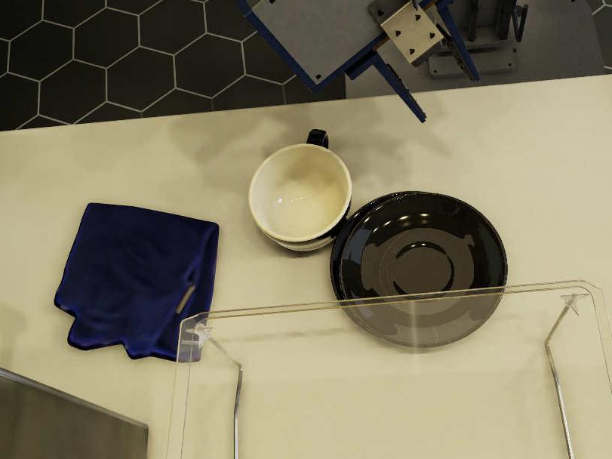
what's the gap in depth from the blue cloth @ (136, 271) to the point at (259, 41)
1.25 m
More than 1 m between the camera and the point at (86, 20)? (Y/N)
Y
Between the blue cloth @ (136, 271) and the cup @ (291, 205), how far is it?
0.17 m
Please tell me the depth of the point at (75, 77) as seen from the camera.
2.02 m
